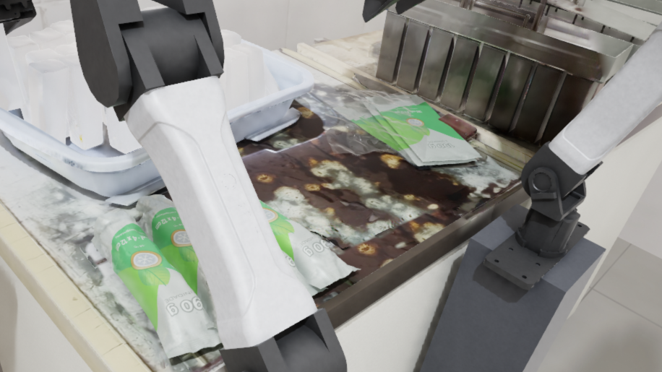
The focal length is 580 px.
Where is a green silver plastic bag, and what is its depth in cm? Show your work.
Location: (118, 232)
Edge pixels: (134, 296), (176, 269)
Size in the image = sqrt((176 - 134)^2 + (296 - 269)^2) = 50 px
True size: about 5.4 cm
Distance = focal length * true size / size in the image = 580 * 5.4 / 50 = 62.6 cm
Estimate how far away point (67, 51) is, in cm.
81.8
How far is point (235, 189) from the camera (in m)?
0.427
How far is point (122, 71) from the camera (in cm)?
39.9
